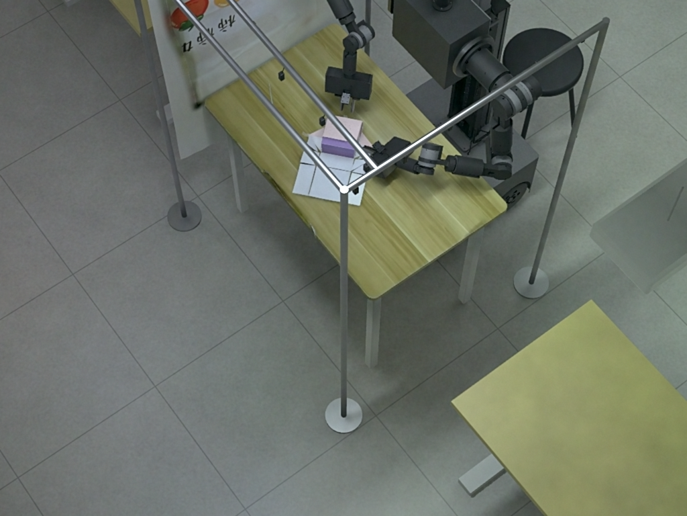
What's the difference between how far the spot at pixel x=27, y=340 is and how far the spot at pixel x=596, y=353 is from the camera? Tell me briefly. -> Around 0.83 m, I think.
How far is the spot at pixel x=121, y=225 to the spot at pixel x=118, y=242? Tell me briefly. -> Just about 0.08 m.
Distance from camera to the spot at pixel x=453, y=279: does it exceed 2 m? Answer yes or no. -> Yes.
